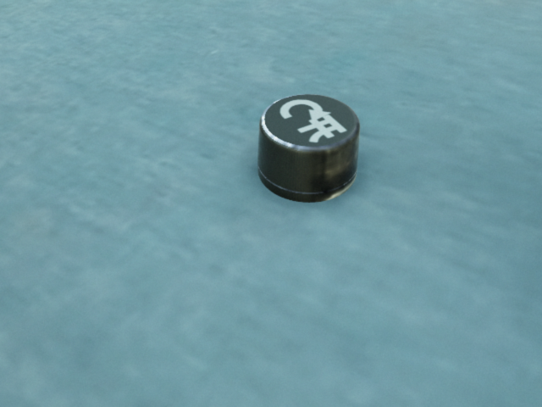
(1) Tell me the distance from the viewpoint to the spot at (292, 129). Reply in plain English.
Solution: Along the camera's viewing axis, the spot at (292, 129) is 15.5 centimeters out.
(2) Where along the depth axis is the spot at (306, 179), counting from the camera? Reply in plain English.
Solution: The spot at (306, 179) appears at a camera distance of 15.5 centimeters.
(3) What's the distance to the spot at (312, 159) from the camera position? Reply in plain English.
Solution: The scene depth at the spot at (312, 159) is 15.1 centimeters.
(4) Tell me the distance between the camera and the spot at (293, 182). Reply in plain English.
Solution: The spot at (293, 182) has a depth from the camera of 15.7 centimeters.
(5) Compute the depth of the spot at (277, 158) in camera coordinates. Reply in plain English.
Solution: Measured from the camera, the spot at (277, 158) is 15.4 centimeters away.
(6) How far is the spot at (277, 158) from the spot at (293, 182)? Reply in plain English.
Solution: distance from the spot at (277, 158) to the spot at (293, 182) is roughly 0.8 centimeters
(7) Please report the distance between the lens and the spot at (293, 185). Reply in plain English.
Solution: From the lens, the spot at (293, 185) is about 15.7 centimeters away.
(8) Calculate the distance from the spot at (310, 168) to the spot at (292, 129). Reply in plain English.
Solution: The vector from the spot at (310, 168) to the spot at (292, 129) has a length of 1.2 centimeters.
